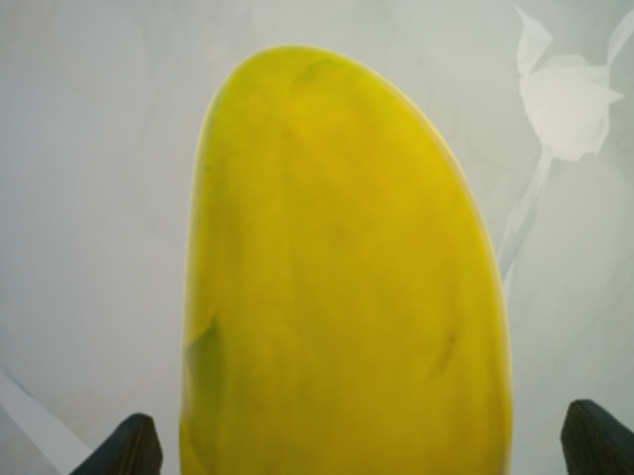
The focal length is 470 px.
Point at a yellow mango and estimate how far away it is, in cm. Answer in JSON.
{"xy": [393, 315], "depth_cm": 5.8}
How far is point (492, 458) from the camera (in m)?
0.07
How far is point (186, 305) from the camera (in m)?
0.07
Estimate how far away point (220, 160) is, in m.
0.06
